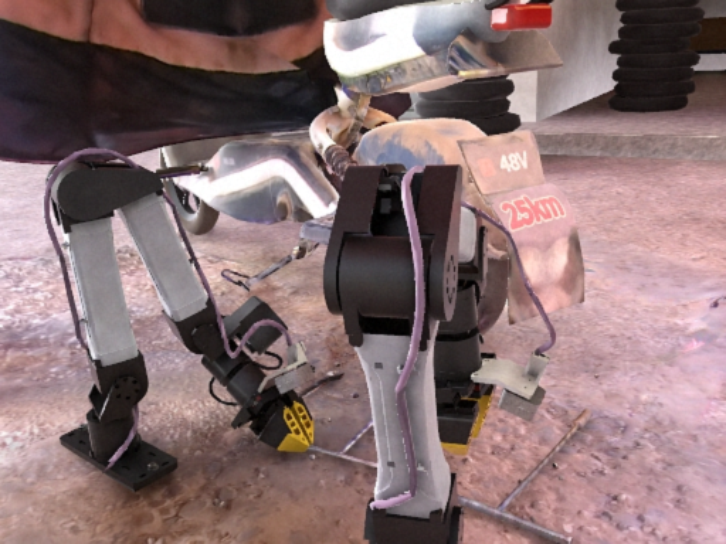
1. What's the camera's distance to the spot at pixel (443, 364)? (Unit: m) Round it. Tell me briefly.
0.81 metres from the camera.
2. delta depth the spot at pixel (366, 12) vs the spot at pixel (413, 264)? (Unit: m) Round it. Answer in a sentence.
That's about 0.68 metres.
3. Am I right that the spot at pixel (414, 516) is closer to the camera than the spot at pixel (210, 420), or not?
yes
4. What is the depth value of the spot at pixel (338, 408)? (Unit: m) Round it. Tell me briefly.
Somewhere near 1.14 metres.
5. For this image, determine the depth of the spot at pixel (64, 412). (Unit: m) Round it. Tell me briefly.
Somewhere near 1.13 metres.
